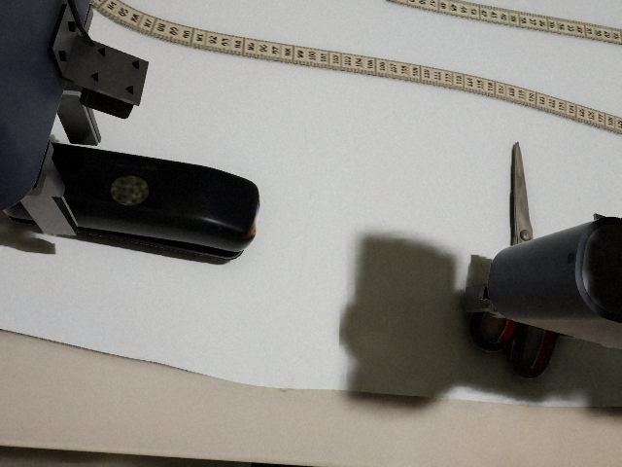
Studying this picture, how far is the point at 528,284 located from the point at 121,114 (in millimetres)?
221

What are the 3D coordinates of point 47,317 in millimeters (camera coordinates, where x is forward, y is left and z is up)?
(370, 169, -54)

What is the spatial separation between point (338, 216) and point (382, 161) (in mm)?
62

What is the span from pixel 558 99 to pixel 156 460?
95.9cm

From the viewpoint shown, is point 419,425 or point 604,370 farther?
point 604,370

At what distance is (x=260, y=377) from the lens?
1.291 feet

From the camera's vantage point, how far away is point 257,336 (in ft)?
1.314

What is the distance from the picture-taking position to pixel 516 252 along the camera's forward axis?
0.317 m

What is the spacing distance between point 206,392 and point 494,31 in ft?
1.307

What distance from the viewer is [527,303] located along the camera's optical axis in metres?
0.302

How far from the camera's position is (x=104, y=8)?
43.8cm

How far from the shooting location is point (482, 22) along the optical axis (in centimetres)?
52.4

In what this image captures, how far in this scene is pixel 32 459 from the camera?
3.474ft

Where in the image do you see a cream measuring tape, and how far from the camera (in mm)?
[240, 48], 456 mm

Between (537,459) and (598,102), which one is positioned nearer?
(537,459)

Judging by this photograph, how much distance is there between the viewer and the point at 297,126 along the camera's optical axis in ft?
1.483

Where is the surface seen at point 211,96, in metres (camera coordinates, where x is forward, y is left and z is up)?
(0.442, 0.076, 0.104)

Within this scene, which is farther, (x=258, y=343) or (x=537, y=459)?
(x=537, y=459)
